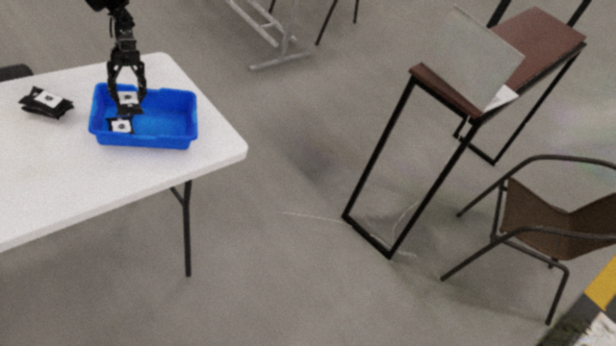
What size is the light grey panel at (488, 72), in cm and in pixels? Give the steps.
Real size: about 42.0 cm
Edge pixels: (436, 33), (518, 95)
Apparent size = sqrt((518 - 436)^2 + (95 - 33)^2) = 103 px
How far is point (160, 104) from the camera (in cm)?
171.1
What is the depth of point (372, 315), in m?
2.260
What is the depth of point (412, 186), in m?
2.904
